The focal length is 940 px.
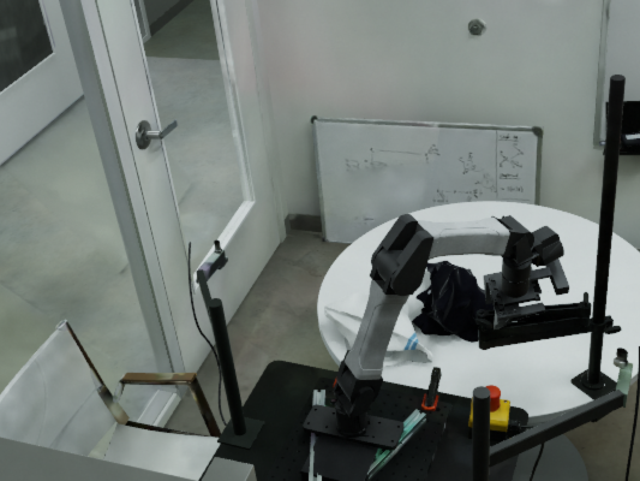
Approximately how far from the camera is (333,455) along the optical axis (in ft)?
6.12

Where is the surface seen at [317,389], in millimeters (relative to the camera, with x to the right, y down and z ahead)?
(-5, 326, 2060)

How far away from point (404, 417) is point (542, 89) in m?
1.77

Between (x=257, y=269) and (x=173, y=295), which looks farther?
(x=257, y=269)

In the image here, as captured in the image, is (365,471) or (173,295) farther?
(173,295)

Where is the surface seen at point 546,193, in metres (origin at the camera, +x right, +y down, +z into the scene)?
(0.866, -0.181, 3.584)

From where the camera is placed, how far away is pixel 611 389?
2.14m

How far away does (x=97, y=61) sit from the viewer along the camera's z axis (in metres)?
2.58

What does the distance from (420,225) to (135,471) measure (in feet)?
3.71

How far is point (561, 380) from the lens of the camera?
2.19 metres

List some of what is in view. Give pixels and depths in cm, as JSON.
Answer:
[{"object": "black pole", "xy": [611, 141], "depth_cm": 179.2}]

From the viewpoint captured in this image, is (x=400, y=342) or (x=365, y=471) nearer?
(x=365, y=471)

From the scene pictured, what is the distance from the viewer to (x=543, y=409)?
2.12 meters

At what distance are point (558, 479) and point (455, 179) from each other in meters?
1.28

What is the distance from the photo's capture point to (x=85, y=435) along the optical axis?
250.3 cm

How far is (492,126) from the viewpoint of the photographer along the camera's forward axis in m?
3.48

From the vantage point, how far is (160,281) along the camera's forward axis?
3057 millimetres

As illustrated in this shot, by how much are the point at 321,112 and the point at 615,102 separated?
2061mm
